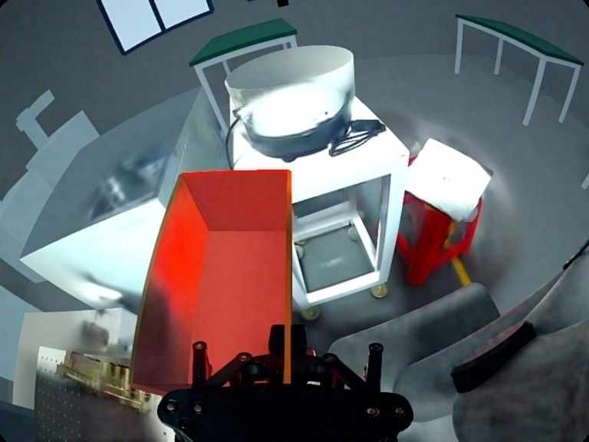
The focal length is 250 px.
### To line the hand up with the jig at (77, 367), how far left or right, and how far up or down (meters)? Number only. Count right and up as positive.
[-0.348, -0.192]

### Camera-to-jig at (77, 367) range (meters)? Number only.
0.246

